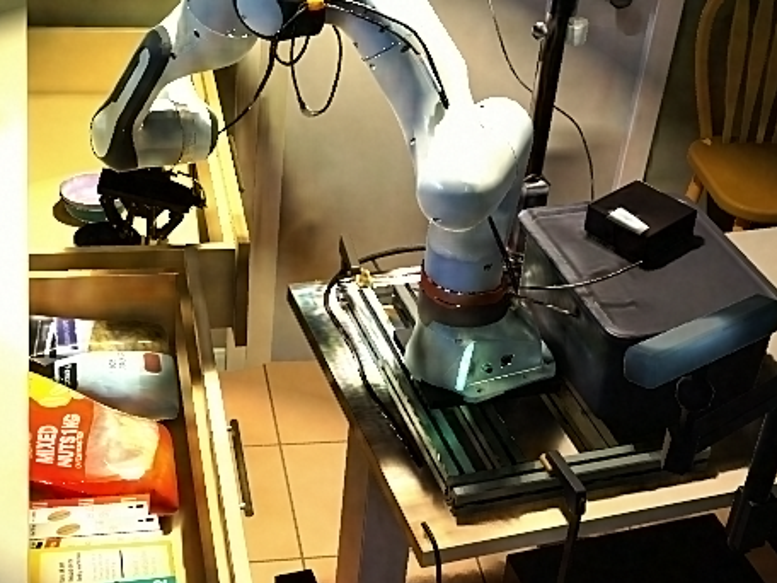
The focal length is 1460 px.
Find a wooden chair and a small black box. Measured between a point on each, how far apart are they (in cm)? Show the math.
Wooden chair: pixel (772, 190), depth ≈ 306.9 cm
Small black box: pixel (651, 227), depth ≈ 212.2 cm
Gap across the image ≈ 39.6 cm
Depth gap = 306.9 − 212.2 = 94.7 cm
Straight-line distance = √(gap across the image² + depth gap²) = √(39.6² + 94.7²) = 102.6 cm
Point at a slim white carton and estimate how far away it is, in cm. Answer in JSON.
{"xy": [69, 513], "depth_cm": 178.7}
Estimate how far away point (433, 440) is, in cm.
199.5
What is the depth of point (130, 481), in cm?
187.2
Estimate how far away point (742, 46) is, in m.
3.089
